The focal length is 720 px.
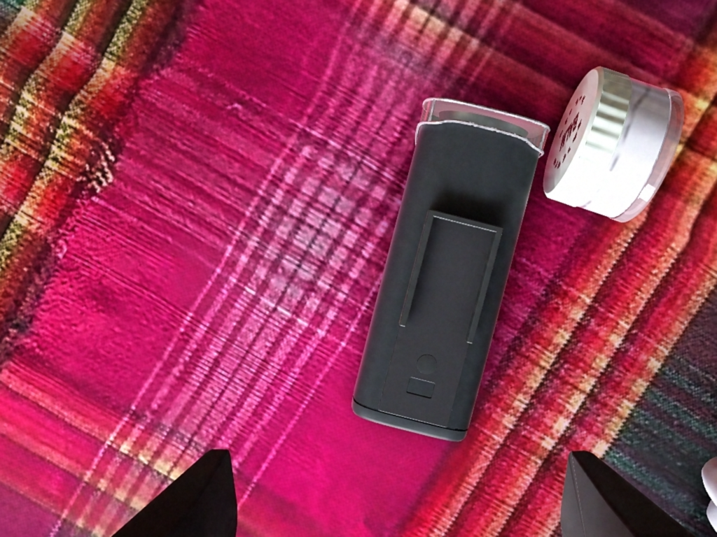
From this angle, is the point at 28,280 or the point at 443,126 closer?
the point at 443,126

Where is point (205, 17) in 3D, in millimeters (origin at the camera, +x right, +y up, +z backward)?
(-34, 56, -163)

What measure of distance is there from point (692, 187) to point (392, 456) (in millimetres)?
92

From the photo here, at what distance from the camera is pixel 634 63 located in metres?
0.16

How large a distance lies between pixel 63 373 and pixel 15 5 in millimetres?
85

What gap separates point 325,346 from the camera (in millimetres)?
167

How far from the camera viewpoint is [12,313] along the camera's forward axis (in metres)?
0.17

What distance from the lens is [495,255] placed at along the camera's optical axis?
0.14 meters

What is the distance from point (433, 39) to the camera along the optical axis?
16.2cm

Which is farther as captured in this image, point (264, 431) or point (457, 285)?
point (264, 431)

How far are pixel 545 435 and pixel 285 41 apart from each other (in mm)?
108

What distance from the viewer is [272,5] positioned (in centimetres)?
16.2

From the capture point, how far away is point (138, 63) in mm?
164

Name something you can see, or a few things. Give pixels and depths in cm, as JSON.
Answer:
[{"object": "black rectangular gadget", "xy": [414, 365], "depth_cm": 14.4}, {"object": "small white jar", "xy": [658, 124], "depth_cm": 13.5}]

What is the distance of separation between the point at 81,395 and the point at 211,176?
6.0 cm

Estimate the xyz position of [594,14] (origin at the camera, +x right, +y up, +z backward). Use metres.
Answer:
(0.052, 0.057, -0.161)

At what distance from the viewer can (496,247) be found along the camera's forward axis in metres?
0.14
